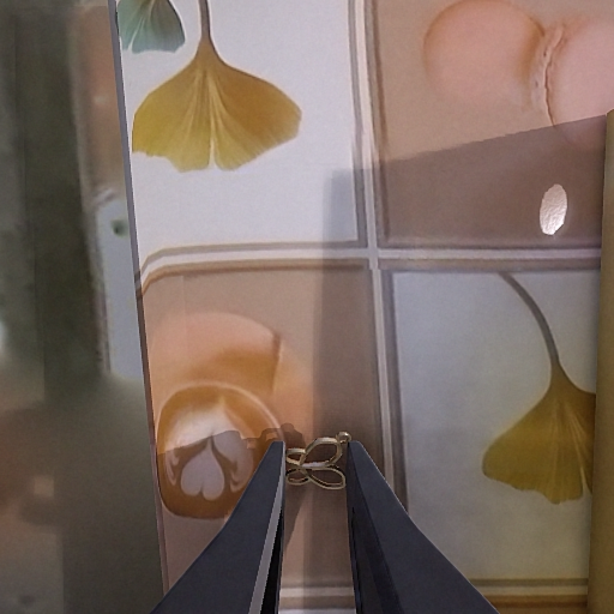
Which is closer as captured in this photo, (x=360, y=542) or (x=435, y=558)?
(x=435, y=558)

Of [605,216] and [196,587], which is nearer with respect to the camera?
[196,587]

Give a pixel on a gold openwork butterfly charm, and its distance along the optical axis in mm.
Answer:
(317, 467), 106 mm

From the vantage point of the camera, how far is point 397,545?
6.4 cm

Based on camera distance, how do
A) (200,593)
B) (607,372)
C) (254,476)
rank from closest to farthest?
(200,593)
(254,476)
(607,372)

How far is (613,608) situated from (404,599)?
103 mm

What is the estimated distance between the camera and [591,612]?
0.121 meters

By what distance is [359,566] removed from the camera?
0.285ft

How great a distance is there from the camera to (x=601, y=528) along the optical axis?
0.118 metres

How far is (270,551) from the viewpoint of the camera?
0.073 metres

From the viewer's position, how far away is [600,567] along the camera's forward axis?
4.65 inches

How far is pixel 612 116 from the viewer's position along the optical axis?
121mm

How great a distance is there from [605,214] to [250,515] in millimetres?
130

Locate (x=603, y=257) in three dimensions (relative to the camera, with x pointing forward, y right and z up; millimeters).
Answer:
(122, 90, 15)

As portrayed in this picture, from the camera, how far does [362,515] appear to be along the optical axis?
7.8 cm

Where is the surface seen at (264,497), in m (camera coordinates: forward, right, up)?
(0.077, -0.008, -0.036)

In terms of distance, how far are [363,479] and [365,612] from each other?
0.026 meters
